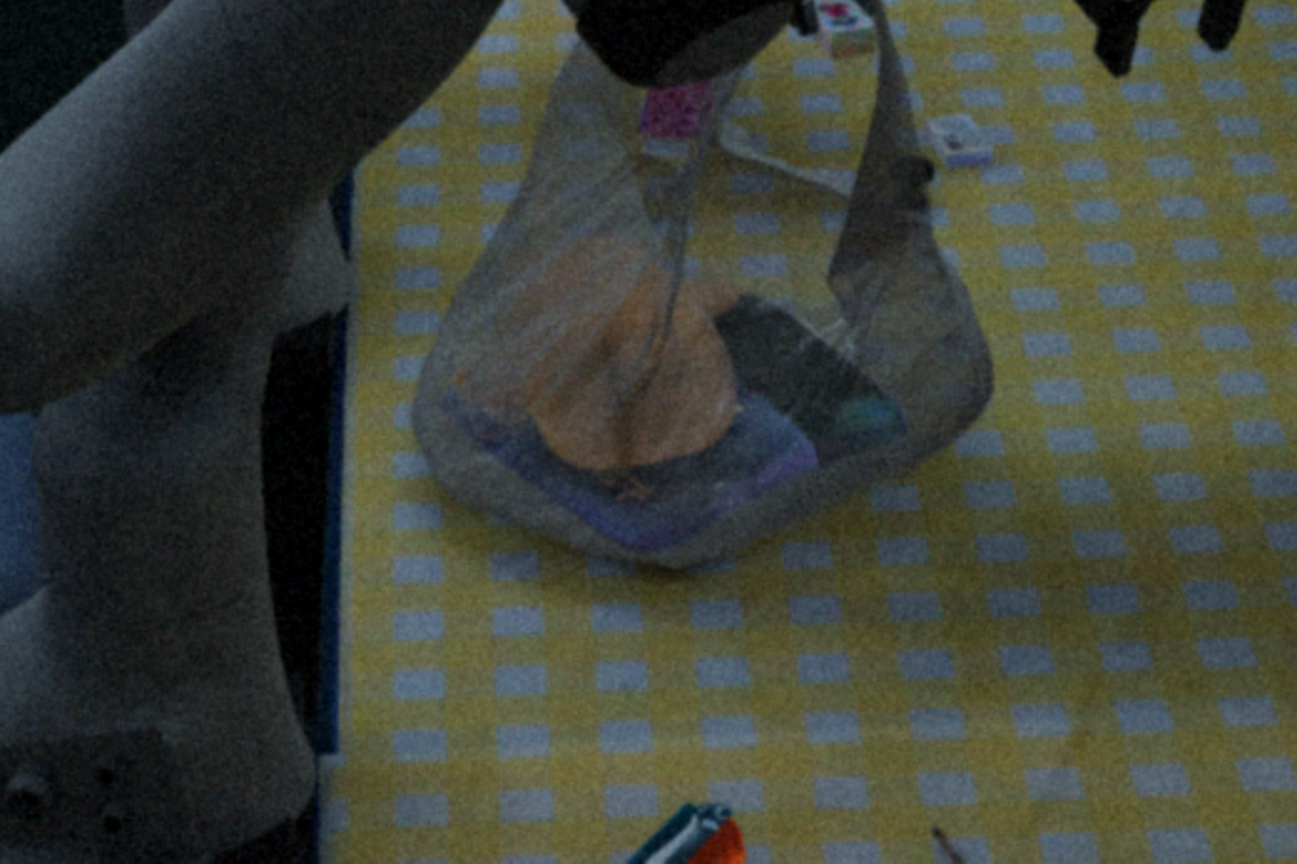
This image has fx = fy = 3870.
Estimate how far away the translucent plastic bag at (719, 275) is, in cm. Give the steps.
Actual span ≈ 31.1 cm
Endpoints: (423, 364), (930, 213)
Span in the image = √((930 - 423)² + (364 - 213)²) = 529 px
Distance from the camera = focal length × actual span / span in the image = 3870 × 31.1 / 529 = 227.5 cm
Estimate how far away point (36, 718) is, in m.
1.914
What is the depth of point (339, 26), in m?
1.622
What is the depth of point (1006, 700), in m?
2.058
